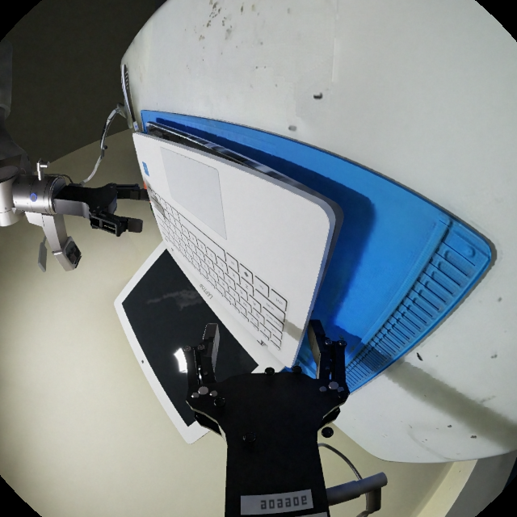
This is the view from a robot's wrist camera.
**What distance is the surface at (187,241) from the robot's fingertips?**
153 millimetres.

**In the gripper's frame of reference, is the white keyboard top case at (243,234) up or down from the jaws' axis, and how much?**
72 millimetres up.

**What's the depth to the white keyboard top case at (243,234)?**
161 millimetres.

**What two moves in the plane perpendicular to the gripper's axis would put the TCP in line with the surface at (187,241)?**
88 millimetres left, then 28 millimetres up.

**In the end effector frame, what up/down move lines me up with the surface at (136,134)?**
167 millimetres up.

